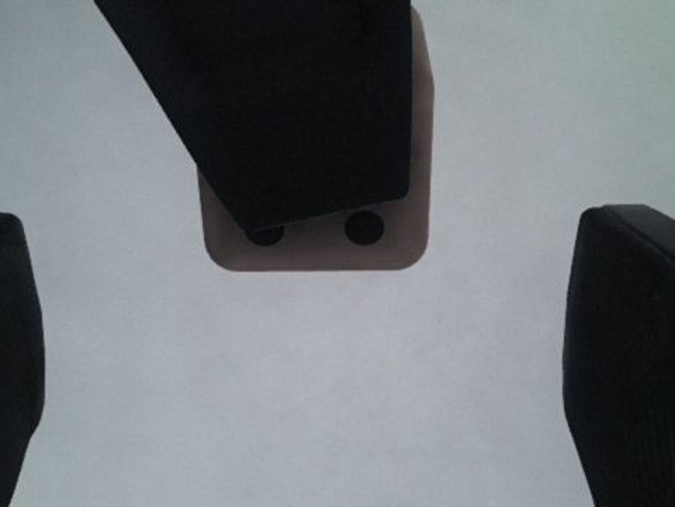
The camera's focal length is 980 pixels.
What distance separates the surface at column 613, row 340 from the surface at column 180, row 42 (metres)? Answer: 0.054 m
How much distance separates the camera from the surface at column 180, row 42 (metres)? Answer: 0.105 m
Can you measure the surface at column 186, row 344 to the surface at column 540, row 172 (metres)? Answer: 0.116 m
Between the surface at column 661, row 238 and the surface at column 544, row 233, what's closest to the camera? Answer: The surface at column 661, row 238
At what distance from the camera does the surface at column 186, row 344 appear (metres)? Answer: 0.274 m
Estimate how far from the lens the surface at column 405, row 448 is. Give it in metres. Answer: 0.268 m
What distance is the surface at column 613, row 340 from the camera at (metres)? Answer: 0.088 m
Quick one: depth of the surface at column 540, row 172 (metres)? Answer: 0.292 m
